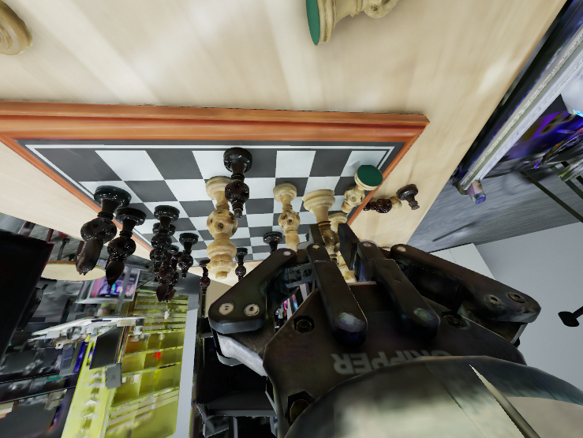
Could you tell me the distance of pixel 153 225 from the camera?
287 millimetres

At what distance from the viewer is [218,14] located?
0.127 m

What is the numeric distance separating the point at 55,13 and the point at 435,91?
0.281 meters

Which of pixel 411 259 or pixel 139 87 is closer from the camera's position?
pixel 411 259

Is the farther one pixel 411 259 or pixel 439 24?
pixel 439 24

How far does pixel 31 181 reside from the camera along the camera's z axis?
0.720 ft

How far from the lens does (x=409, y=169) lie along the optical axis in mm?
285

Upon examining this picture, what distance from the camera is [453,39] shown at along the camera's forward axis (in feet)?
0.509

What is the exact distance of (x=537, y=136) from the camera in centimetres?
43.6

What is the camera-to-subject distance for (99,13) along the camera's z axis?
120 millimetres

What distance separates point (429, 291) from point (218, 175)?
0.210 metres

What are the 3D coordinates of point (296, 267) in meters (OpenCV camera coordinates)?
(0.003, 0.029, 0.117)

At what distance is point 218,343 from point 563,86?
552mm

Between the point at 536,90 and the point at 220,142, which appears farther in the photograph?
the point at 536,90

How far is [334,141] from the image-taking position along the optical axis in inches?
7.85

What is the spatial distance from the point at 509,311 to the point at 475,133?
255 mm

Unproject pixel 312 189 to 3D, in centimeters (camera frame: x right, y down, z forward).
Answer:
(2.7, -3.8, 26.4)
